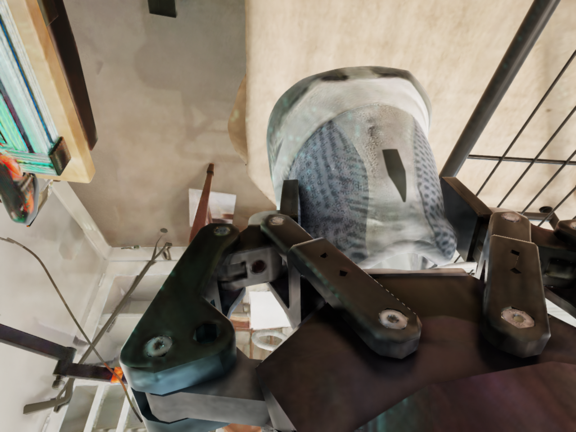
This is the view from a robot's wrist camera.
The z-distance from the camera to pixel (60,381) is 66 cm.
The difference in camera distance, pixel (165,252) minus the black metal shoe rack at (507,75), is 172 cm.
Going straight from the black metal shoe rack at (507,75) to pixel (60,381) covers 83 cm.
Along the camera's viewing axis, pixel (412,389) is 7 cm out.
The Euclidean distance from pixel (545,141) to pixel (165,252) measures 185 cm.
Pixel (267,61) lies at roughly 38 cm from the camera.
In this image, the depth of pixel (545,141) is roughly 45 cm.
In the real scene, pixel (273,300) and pixel (412,389) are separated by 140 cm, point to point.
